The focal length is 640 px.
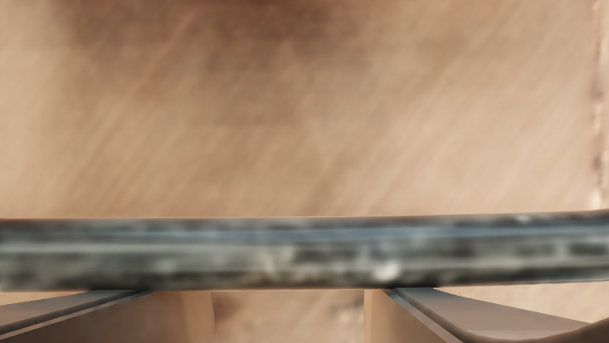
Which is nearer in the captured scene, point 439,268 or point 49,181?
point 439,268

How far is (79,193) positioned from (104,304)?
0.170 ft

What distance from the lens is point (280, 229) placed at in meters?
0.069

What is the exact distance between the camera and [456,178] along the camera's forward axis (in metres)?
0.110

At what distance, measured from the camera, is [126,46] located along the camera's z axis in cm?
10.7

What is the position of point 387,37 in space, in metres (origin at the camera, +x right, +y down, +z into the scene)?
(0.014, -0.023, 0.107)

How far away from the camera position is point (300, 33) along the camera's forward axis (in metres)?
0.107

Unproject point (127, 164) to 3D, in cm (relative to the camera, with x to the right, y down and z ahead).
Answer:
(-3.0, -0.1, 10.8)

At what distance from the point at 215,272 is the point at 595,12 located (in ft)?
0.266

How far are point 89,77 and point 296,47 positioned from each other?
35mm

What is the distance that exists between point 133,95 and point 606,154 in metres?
0.082

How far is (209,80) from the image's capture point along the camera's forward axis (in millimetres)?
108

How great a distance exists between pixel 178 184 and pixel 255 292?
2.3cm

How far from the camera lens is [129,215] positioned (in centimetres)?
10.9

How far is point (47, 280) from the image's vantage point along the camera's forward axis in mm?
69

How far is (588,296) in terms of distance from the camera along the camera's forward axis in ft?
0.366

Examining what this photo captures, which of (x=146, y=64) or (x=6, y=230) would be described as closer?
(x=6, y=230)

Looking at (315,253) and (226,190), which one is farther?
(226,190)

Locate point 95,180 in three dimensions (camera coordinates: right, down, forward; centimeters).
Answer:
(-3.5, 0.1, 10.9)

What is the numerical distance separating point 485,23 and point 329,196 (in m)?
0.040

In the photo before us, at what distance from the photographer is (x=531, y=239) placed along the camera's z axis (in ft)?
0.224
